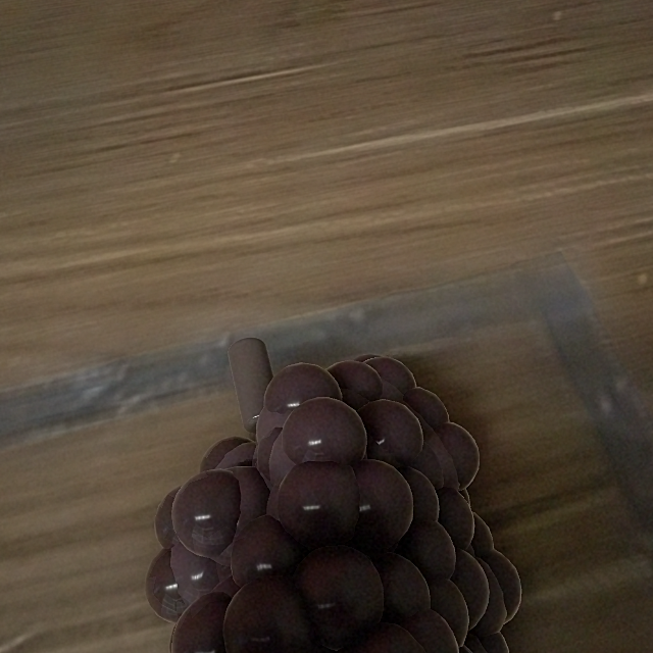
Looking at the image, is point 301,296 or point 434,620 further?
point 301,296

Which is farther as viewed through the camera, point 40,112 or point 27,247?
point 40,112

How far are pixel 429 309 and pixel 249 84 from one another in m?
0.13

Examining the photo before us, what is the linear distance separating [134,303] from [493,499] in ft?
0.45

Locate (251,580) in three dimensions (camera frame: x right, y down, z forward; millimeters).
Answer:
(-15, 52, 124)

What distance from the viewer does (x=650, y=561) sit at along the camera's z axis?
17.5 cm

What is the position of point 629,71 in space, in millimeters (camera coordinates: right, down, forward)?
(134, -113, 269)

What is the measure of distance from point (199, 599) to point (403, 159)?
0.18 metres

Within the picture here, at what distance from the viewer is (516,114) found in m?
0.26

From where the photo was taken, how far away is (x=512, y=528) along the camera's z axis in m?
0.18

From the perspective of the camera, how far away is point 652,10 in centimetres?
28.8

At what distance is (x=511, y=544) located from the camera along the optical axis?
17.7 cm

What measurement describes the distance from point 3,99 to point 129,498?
0.19 m

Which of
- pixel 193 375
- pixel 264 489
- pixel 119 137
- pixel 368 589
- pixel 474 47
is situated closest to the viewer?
pixel 368 589

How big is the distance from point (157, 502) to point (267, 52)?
202 mm

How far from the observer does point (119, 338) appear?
8.21 inches

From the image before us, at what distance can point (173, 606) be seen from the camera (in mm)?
146

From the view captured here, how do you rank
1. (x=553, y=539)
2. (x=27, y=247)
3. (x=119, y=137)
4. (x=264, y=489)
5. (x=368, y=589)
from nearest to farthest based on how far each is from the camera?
(x=368, y=589), (x=264, y=489), (x=553, y=539), (x=27, y=247), (x=119, y=137)

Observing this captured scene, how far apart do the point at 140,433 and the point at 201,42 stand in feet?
0.61

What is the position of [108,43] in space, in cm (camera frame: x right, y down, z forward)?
(-10.0, -13.0, 27.8)

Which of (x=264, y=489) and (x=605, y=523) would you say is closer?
(x=264, y=489)

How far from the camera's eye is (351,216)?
0.762 feet

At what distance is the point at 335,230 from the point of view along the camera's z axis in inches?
9.03
